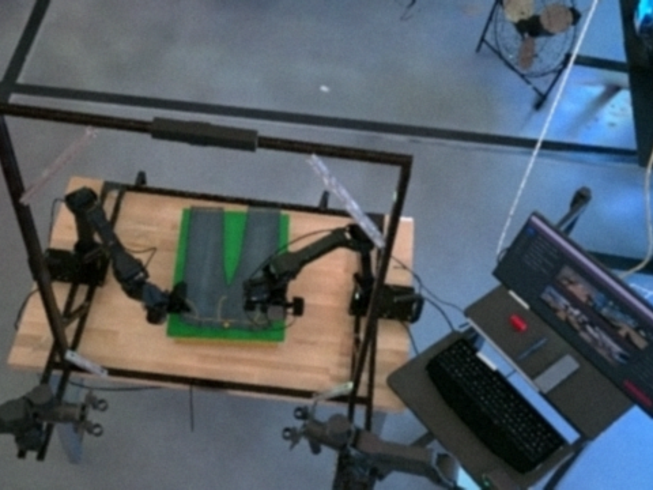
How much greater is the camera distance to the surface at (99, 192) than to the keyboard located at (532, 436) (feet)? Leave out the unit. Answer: 1.7
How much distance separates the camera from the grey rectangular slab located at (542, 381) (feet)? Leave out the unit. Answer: 8.5
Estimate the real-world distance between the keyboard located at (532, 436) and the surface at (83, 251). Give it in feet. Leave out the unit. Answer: 4.8
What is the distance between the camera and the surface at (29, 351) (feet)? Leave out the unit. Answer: 8.8
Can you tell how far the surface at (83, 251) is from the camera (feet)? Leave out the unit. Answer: 8.9
